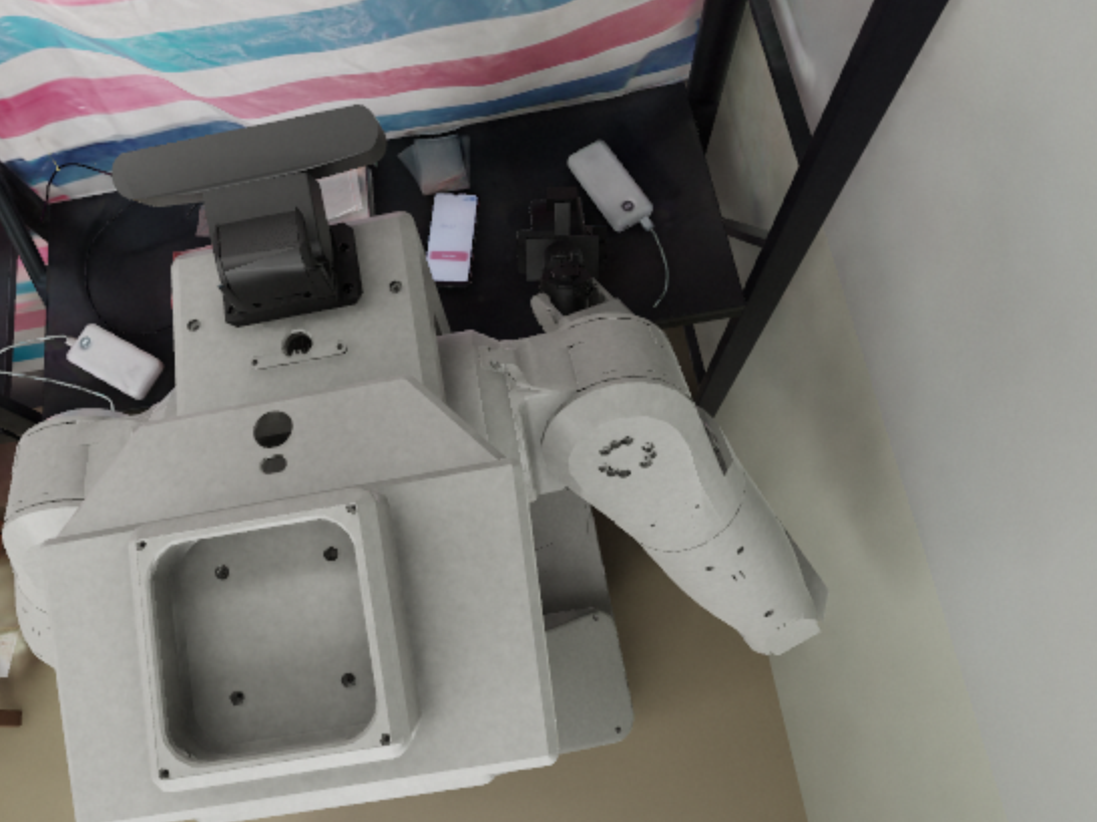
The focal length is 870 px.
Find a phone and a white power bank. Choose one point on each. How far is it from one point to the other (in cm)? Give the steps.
Phone: pixel (459, 248), depth ≈ 136.4 cm
White power bank: pixel (117, 354), depth ≈ 135.3 cm
Gap in the image plane ≈ 55.5 cm
Depth gap = 136.4 - 135.3 = 1.1 cm
Total distance = √(gap in the image plane² + depth gap²) = √(55.5² + 1.1²) = 55.5 cm
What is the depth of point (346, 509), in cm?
42.5
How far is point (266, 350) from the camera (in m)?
0.607
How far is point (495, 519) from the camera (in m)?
0.466
